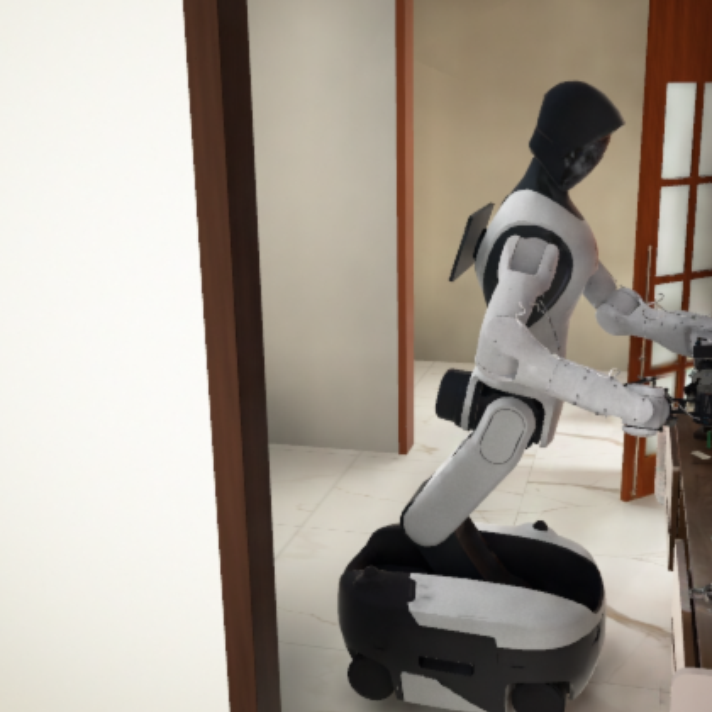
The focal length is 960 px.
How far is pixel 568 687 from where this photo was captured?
255.6cm

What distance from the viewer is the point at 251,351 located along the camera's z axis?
1.274 meters

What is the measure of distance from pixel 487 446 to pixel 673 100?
185.1 cm

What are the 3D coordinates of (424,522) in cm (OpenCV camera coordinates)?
(18.9, 45.9, 261.8)

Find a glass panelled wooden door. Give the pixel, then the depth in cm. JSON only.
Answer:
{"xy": [690, 82], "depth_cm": 363.1}

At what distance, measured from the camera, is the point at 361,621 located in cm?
254.4

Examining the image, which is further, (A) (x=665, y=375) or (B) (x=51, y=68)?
(A) (x=665, y=375)

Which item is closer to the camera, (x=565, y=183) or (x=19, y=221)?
(x=19, y=221)

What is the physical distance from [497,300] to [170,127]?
3.413 feet

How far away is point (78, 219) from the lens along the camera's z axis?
1257 mm

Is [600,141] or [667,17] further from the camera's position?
[667,17]

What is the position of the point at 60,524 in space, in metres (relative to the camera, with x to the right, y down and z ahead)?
(-0.424, 0.243, 1.387)

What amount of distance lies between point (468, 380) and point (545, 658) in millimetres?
744

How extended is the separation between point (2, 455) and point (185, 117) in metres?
0.560

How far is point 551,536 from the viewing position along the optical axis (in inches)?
110.77

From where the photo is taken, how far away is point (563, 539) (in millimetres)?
2816

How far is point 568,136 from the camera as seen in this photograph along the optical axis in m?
2.267

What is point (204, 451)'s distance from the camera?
1291mm
